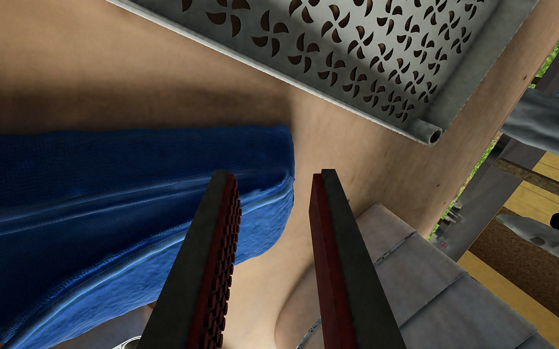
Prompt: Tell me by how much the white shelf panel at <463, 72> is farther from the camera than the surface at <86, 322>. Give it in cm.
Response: 8.0 cm.

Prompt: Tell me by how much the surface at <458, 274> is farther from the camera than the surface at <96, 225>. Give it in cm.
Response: 9.7 cm.

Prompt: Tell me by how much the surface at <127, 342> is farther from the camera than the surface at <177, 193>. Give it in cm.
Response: 5.2 cm.

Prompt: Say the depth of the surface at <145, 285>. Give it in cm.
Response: 12.7 cm.

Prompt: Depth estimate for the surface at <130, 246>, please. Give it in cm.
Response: 12.1 cm.

